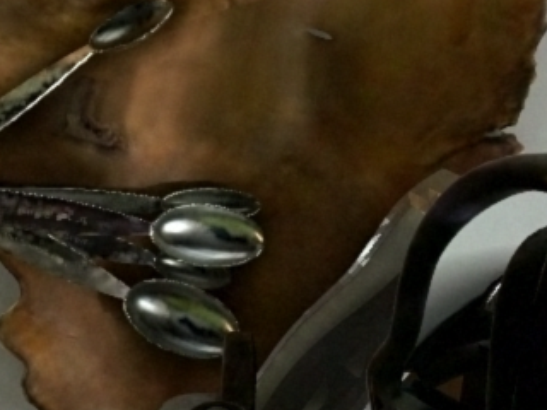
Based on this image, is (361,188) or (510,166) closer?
(510,166)

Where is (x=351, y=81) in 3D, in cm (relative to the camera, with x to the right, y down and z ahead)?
(3.2, -5.1, 27.6)

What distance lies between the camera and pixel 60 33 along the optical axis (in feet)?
0.854

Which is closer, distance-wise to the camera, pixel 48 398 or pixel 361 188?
pixel 48 398

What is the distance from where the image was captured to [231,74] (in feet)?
0.869

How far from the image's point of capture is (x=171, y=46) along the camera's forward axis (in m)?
0.259

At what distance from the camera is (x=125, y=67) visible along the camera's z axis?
0.262 m

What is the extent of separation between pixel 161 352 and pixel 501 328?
0.654ft

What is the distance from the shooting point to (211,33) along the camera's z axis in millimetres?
257

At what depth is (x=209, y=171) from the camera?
0.278 m

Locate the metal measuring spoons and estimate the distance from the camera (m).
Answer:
(207, 246), 0.279 m

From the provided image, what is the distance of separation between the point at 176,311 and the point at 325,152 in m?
0.093

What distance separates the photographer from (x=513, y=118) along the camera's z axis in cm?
24.4

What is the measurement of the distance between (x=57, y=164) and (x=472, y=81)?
0.526 feet

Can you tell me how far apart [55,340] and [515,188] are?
0.672 feet

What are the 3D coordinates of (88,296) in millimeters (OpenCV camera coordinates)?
(-75, 37, 267)

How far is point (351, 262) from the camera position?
0.288 m
